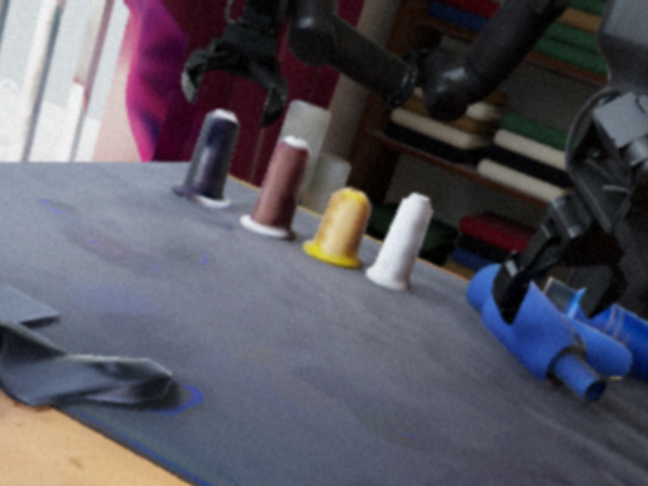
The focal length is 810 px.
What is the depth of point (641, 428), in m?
0.829
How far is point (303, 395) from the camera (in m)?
0.630
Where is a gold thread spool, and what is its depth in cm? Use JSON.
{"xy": [335, 235], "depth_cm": 100.9}
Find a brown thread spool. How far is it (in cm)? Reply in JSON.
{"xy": [275, 190], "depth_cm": 102.5}
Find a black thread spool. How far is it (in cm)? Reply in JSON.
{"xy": [221, 128], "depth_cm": 105.5}
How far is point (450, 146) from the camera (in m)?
2.576
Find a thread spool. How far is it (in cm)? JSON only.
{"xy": [412, 230], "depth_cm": 98.7}
